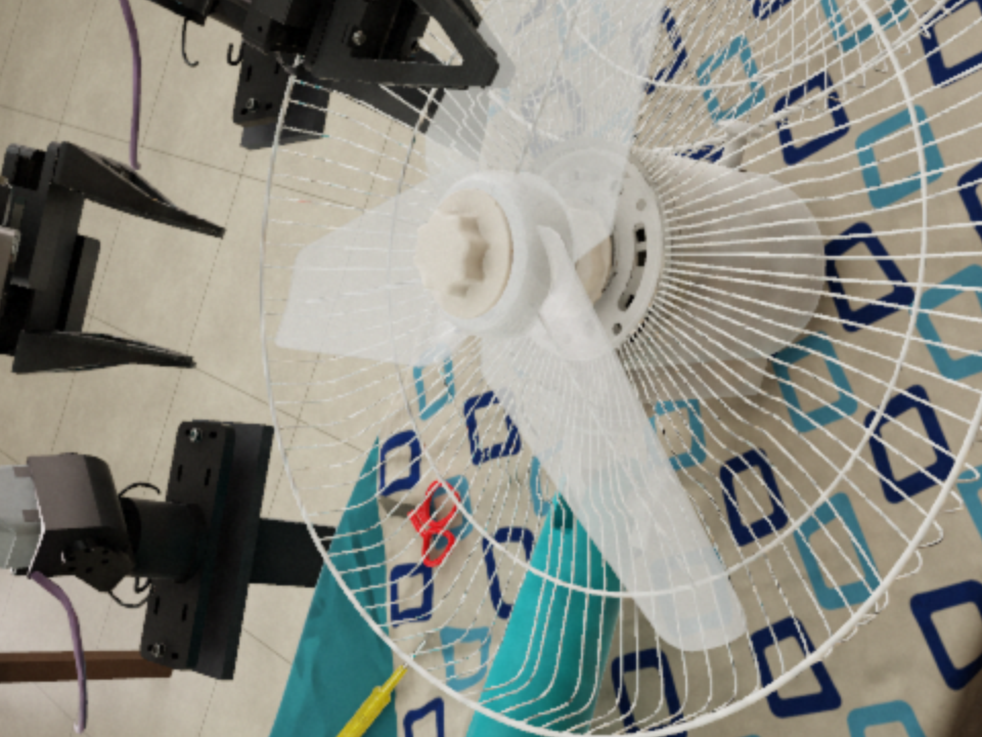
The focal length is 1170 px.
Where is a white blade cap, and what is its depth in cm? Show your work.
Pixel: (465, 289)
Edges: (431, 217), (505, 290)
Apparent size = sqrt((505 - 431)^2 + (290 - 217)^2) = 104 px
True size: about 4.6 cm
Depth = focal length * true size / apparent size = 1170 * 4.6 / 104 = 51.8 cm
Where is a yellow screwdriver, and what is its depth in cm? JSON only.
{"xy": [350, 729], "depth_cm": 81.8}
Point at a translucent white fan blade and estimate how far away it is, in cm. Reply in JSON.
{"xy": [557, 109], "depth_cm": 51.0}
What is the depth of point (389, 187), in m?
2.07
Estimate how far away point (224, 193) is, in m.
2.39
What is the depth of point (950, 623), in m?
0.58
